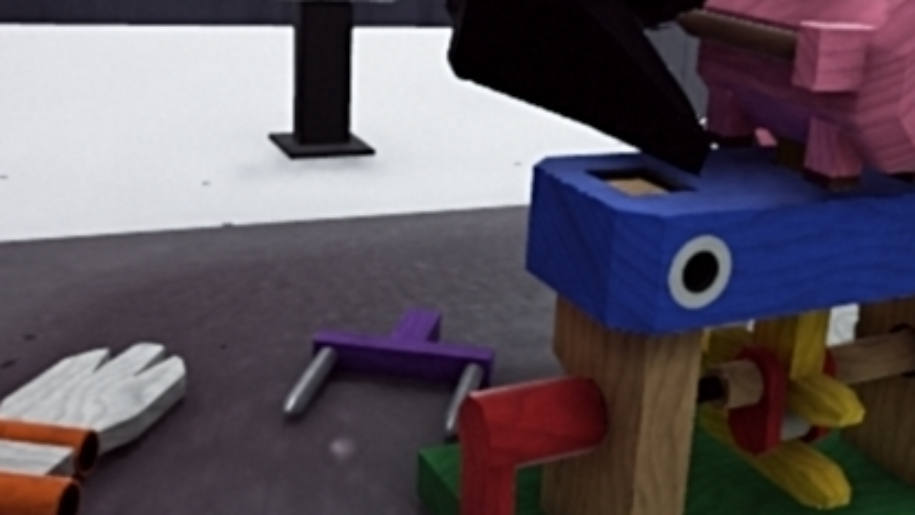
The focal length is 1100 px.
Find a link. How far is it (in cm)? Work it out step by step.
Pixel: (412, 355)
Opposite edges: (312, 359), (492, 379)
Apparent size = sqrt((492 - 312)**2 + (379 - 359)**2) = 181 px
True size ~ 6.7 cm
Depth = focal length * true size / apparent size = 1100 * 6.7 / 181 = 40.7 cm
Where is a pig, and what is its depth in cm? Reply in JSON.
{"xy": [869, 75], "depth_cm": 24.6}
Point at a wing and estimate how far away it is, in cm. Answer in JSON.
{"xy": [45, 454], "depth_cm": 32.0}
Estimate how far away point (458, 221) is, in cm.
61.9
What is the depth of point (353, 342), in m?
0.414
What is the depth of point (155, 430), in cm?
36.3
